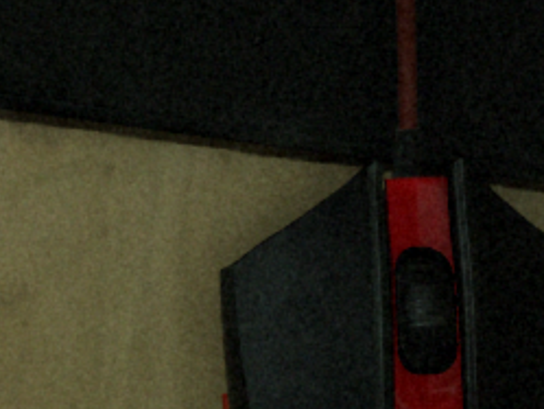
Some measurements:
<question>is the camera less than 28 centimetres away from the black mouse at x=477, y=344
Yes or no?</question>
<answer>Yes.</answer>
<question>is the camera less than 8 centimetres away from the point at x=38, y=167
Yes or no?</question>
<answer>No.</answer>
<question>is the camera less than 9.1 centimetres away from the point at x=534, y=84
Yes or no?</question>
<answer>No.</answer>
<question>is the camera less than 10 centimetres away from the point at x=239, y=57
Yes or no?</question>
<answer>No.</answer>
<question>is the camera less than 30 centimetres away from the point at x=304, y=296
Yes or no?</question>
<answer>Yes.</answer>
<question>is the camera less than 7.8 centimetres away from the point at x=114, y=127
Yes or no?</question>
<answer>No.</answer>
